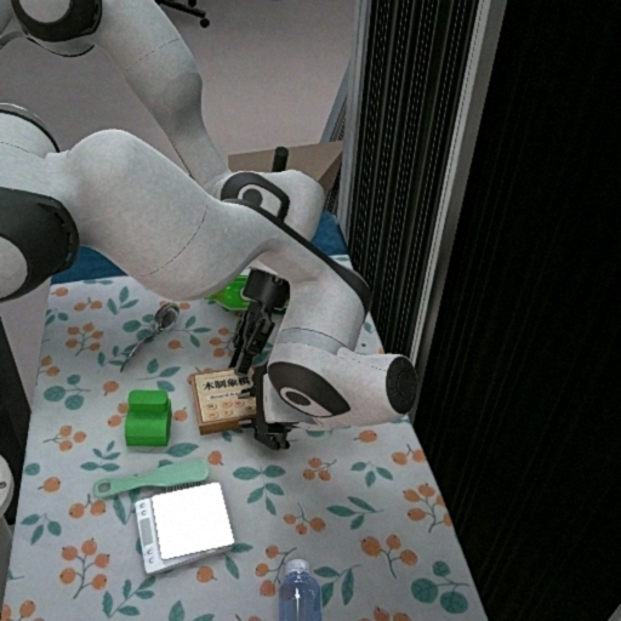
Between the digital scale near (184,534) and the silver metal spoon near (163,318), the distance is forty-four centimetres.
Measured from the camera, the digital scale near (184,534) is ninety-three centimetres away.
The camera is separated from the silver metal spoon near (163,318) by one hundred twenty-four centimetres.
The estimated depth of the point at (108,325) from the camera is one hundred twenty-four centimetres.
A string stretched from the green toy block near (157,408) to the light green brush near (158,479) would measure eleven centimetres.
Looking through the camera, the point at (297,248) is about seventy-eight centimetres away.
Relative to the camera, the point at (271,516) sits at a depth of ninety-eight centimetres.
